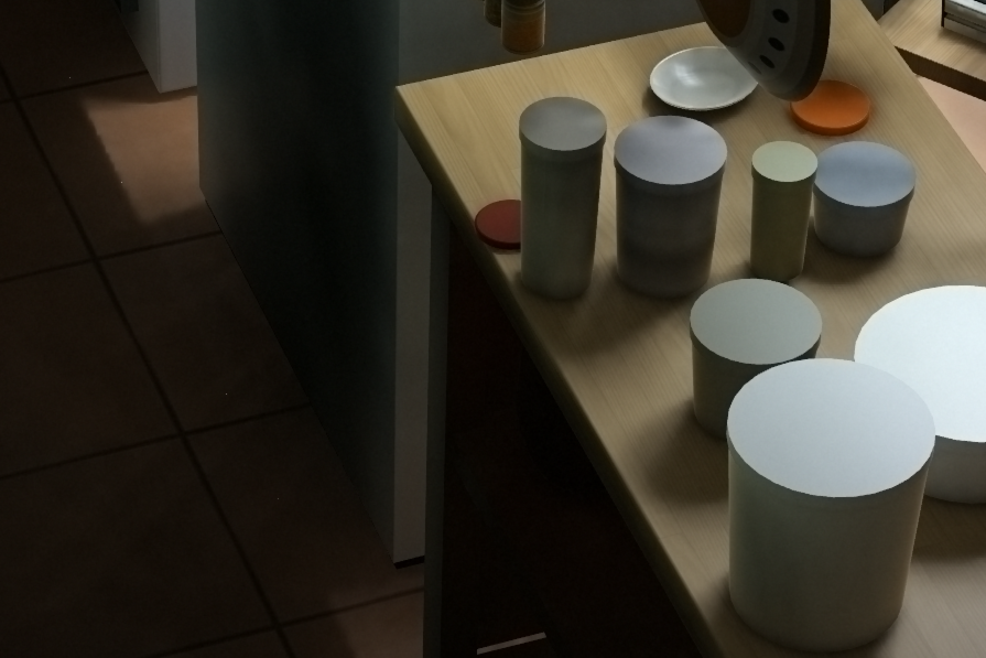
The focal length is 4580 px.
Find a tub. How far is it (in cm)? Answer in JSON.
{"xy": [675, 219], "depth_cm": 440.7}
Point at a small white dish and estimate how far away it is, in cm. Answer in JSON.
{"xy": [703, 75], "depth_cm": 475.1}
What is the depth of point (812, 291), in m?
4.493
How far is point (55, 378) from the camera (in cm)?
573.2
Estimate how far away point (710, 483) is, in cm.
427.2
